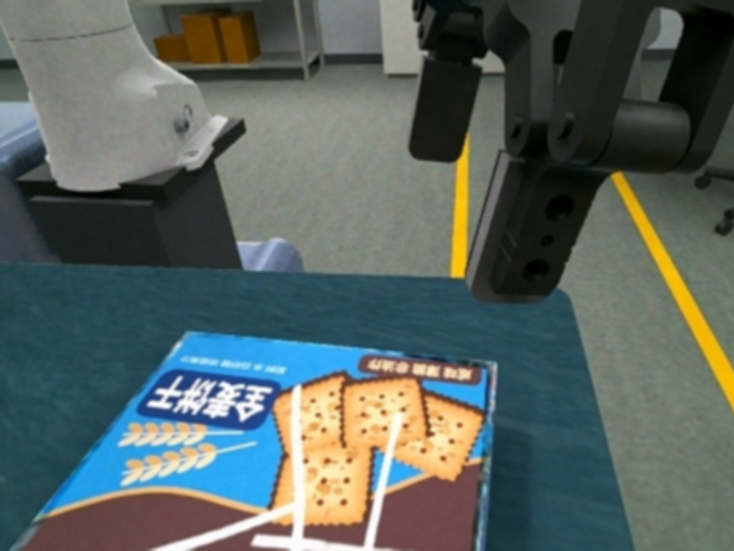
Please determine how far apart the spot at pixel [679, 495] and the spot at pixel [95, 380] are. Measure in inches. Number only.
41.9

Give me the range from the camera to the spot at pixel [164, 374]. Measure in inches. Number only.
10.1

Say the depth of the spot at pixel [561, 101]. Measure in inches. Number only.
3.2

